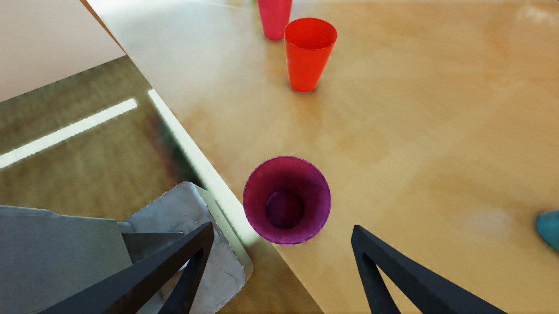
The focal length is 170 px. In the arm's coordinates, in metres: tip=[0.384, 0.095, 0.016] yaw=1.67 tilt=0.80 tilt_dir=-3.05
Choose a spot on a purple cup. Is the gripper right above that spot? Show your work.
Purple cup: pixel (272, 200)
Where the gripper would land: (280, 231)
Error right in the picture: about -0.012 m
Error up in the picture: about 0.037 m
Picture right, in the arm's axes = (cos(yaw), sin(yaw)) = (cos(1.67), sin(1.67)) = (-0.099, 0.995)
Picture up, in the arm's axes = (-sin(yaw), cos(yaw)) = (-0.995, -0.099)
Move = error right * picture right + error up * picture up = -0.012 * (-0.099, 0.995) + 0.037 * (-0.995, -0.099) = (-0.036, -0.016) m
Goal = tip + move = (0.384, 0.095) + (-0.036, -0.016) = (0.348, 0.079) m
Length of the move = sqrt((-0.036)^2 + (-0.016)^2) = 0.039 m
Lined up (within 0.02 m)? 0.039 >= 0.02, so no
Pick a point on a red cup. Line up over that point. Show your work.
Red cup: pixel (315, 48)
Where the gripper would land: (280, 231)
Error right in the picture: about 0.051 m
Error up in the picture: about 0.288 m
Picture right, in the arm's axes = (cos(yaw), sin(yaw)) = (cos(1.67), sin(1.67)) = (-0.099, 0.995)
Picture up, in the arm's axes = (-sin(yaw), cos(yaw)) = (-0.995, -0.099)
Move = error right * picture right + error up * picture up = 0.051 * (-0.099, 0.995) + 0.288 * (-0.995, -0.099) = (-0.292, 0.022) m
Goal = tip + move = (0.384, 0.095) + (-0.292, 0.022) = (0.092, 0.117) m
Length of the move = sqrt((-0.292)^2 + 0.022^2) = 0.293 m
Lined up to begin with (within 0.02 m)? 0.293 >= 0.02, so no
